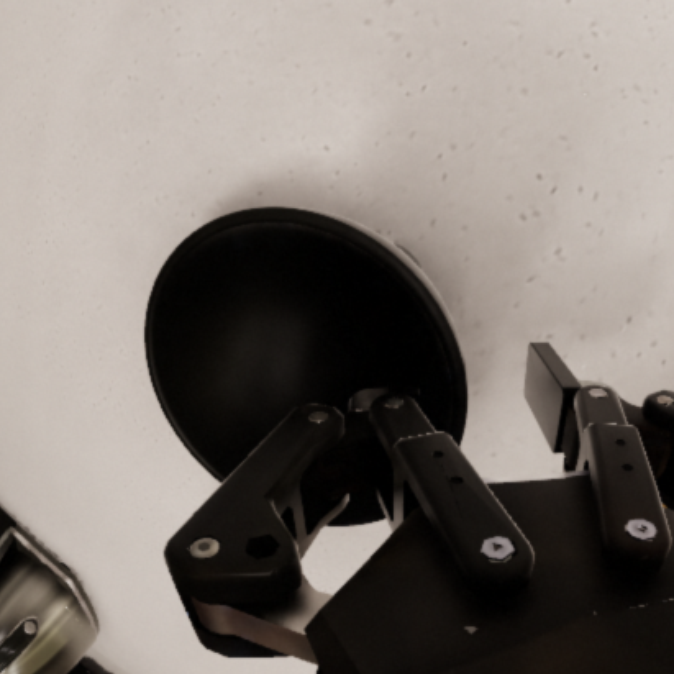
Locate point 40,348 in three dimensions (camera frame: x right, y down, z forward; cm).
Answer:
(-20.7, 0.8, 31.4)

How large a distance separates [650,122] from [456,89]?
0.242 ft

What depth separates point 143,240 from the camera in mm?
246

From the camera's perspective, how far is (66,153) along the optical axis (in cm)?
24.5

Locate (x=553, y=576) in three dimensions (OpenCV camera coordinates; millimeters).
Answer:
(34, 39, 70)

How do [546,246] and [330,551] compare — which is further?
[330,551]

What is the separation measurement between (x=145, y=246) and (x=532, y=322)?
0.190 metres

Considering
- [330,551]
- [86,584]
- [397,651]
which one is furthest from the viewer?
[86,584]

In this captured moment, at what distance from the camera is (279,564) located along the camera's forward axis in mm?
77

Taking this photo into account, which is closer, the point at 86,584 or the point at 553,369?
the point at 553,369

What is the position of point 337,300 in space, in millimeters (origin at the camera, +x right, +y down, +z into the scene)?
(0, -15, 212)

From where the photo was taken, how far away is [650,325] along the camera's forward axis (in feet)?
0.578

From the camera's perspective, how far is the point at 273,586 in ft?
0.250

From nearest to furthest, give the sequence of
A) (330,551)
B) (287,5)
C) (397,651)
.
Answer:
(397,651) < (287,5) < (330,551)

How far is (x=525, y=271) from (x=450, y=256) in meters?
0.031

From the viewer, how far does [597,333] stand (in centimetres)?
18.6

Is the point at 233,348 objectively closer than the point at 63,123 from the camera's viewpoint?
Yes

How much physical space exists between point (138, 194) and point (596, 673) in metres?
0.258

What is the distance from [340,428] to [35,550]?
0.488 metres

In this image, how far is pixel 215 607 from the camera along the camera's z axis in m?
0.078

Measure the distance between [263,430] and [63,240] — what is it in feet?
0.557

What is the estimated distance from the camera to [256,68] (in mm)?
193

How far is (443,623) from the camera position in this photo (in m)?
0.065
